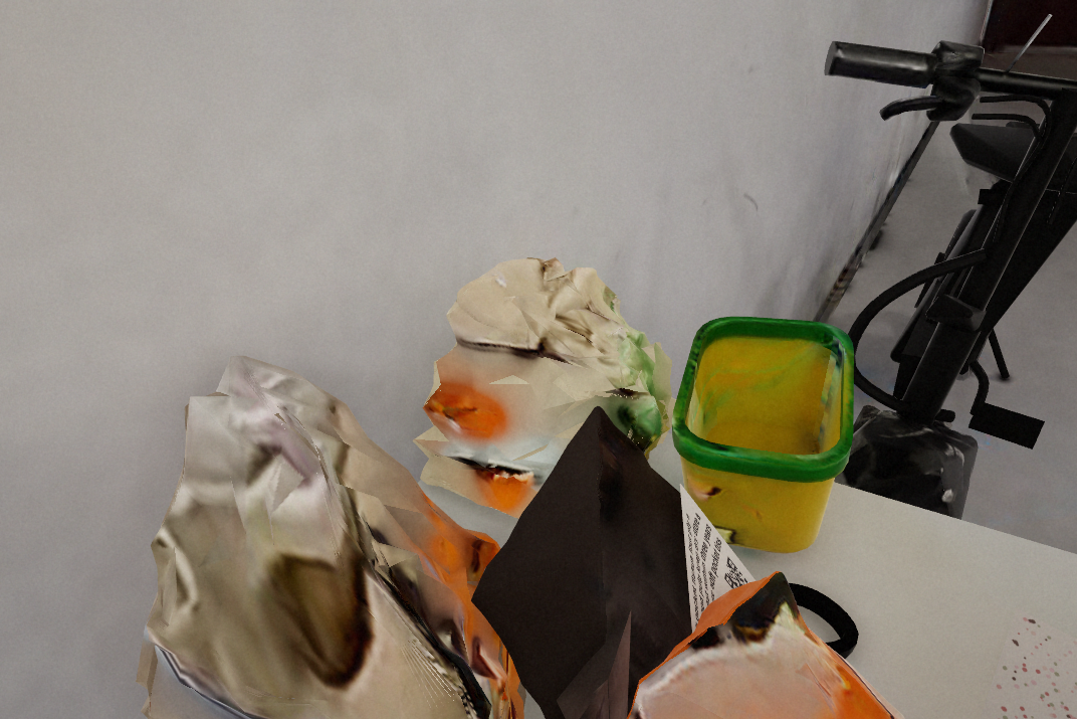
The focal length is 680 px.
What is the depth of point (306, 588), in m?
0.270
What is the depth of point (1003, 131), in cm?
110.1
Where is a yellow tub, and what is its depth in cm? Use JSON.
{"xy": [777, 402], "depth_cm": 48.4}
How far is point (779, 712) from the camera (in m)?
0.248
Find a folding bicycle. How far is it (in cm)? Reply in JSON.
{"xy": [1058, 167], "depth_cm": 99.3}
